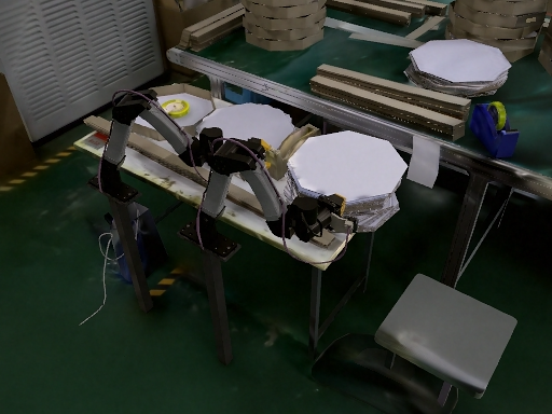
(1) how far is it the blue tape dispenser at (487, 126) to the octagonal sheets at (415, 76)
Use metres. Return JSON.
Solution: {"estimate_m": 0.43}
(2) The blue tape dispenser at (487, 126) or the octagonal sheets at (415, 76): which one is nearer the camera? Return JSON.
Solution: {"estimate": "blue tape dispenser"}
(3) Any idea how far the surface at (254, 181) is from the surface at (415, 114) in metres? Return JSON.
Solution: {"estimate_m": 0.75}
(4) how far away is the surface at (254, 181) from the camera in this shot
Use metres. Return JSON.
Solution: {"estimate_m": 1.43}
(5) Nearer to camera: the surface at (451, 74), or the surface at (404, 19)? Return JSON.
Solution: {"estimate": "surface at (451, 74)"}
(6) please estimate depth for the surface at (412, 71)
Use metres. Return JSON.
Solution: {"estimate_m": 2.10}
